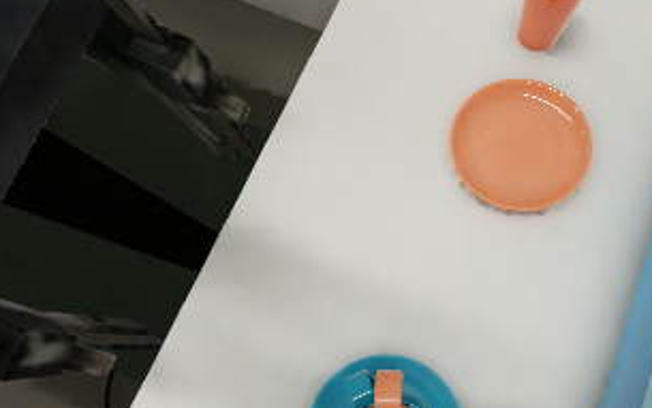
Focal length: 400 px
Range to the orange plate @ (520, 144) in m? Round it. It's roughly 0.27 meters from the lens.
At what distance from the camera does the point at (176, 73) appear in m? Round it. The point at (176, 73) sits about 0.27 meters away.
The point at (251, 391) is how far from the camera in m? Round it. The point at (251, 391) sits about 0.26 meters away.
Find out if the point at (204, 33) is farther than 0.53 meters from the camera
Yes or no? Yes.
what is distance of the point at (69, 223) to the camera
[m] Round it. I'd estimate 0.43 meters.
